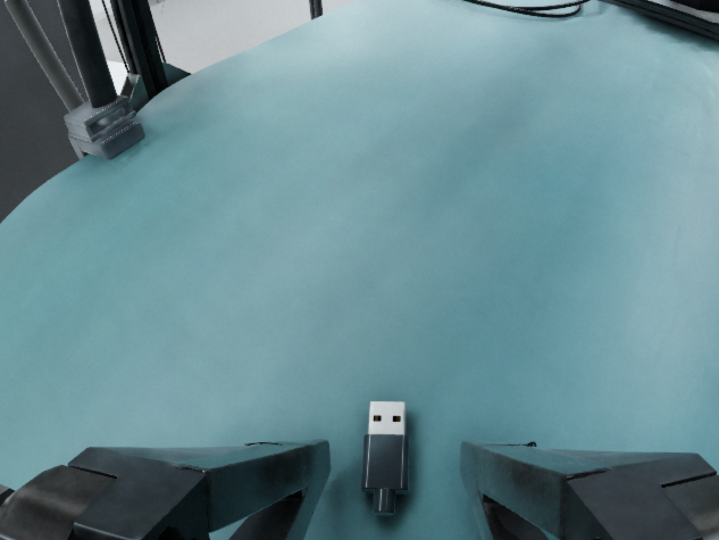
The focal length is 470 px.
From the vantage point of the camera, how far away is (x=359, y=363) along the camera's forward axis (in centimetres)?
16.7

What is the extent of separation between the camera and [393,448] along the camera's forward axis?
137mm

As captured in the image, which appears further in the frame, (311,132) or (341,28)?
(341,28)

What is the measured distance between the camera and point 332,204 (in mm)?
226

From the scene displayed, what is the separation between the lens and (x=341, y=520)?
0.13 meters

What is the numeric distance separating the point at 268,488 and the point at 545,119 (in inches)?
10.32

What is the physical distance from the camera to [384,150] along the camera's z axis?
0.25m

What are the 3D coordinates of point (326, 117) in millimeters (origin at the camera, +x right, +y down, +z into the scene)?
(-22, -94, 281)

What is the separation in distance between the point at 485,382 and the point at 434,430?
26 mm

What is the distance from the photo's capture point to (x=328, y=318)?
18.1 cm

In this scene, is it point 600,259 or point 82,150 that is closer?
point 600,259

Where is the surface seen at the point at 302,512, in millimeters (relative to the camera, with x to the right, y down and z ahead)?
(-16, 61, 108)

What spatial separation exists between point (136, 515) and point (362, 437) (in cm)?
10.3

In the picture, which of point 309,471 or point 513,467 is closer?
point 513,467

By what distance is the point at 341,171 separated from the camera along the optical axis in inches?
9.56

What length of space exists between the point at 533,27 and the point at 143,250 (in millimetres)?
382

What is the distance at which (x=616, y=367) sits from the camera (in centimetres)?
15.3

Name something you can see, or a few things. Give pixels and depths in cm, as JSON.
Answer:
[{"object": "coiled black cable", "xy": [527, 11], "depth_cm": 39.2}]
